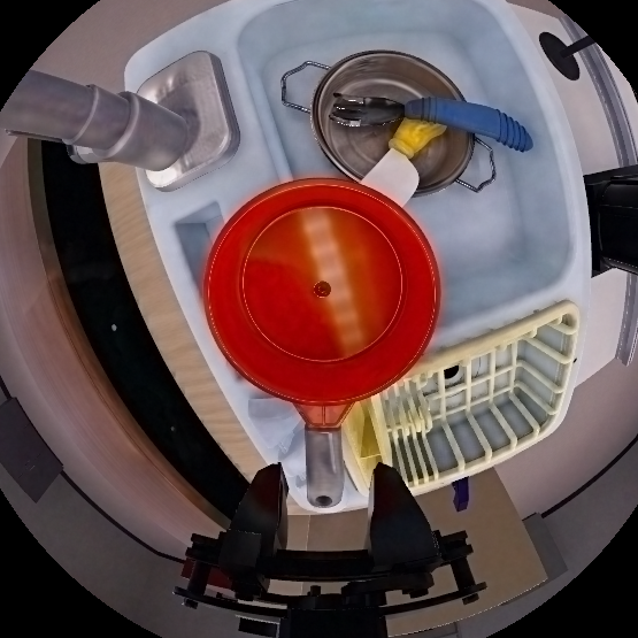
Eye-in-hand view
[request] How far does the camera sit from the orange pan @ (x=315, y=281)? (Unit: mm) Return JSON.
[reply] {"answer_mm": 117}
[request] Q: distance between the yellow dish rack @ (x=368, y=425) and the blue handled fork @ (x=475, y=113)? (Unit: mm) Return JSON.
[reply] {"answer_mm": 219}
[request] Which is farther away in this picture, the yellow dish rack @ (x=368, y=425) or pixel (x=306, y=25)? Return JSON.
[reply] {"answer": "yellow dish rack @ (x=368, y=425)"}
